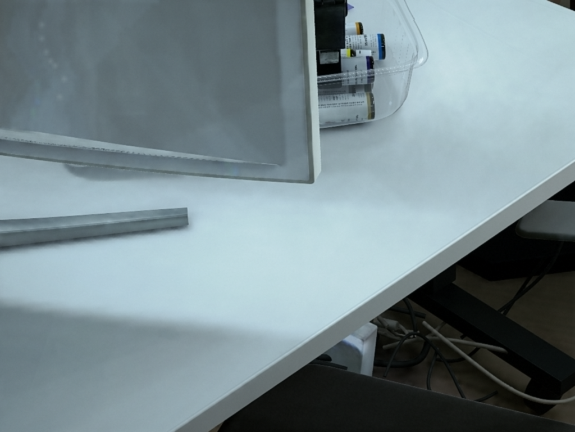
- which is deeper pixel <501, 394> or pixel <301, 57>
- Pixel <501, 394>
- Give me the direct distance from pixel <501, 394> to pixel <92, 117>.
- 118.6 cm
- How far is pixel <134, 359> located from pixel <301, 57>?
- 25.0 cm
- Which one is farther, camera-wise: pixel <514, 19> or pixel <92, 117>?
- Pixel <514, 19>
